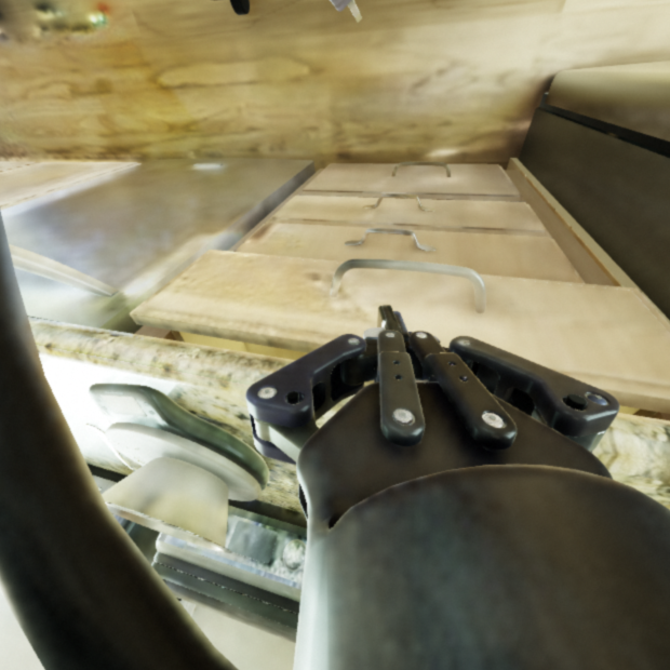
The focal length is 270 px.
Prompt: Is the bowl located at [157, 484] further back in the scene than the point at [208, 271]? Yes or no?
Response: No.

Prompt: Tell me the distance from the viewpoint to the point at [197, 377]. Use cm.
Response: Approx. 21.1 centimetres.

Prompt: which of the point at [594, 136] and the point at [201, 80] does the camera see from farther away
Response: The point at [201, 80].

Prompt: please estimate depth for the point at [544, 437]
Use cm.
Response: Approx. 8.0 centimetres.

Prompt: what is distance of the point at [14, 103] to the camera
Use cm.
Response: Approx. 103.6 centimetres.

Prompt: camera to the point at [256, 522] distance pls
Use cm.
Response: Approx. 39.6 centimetres.

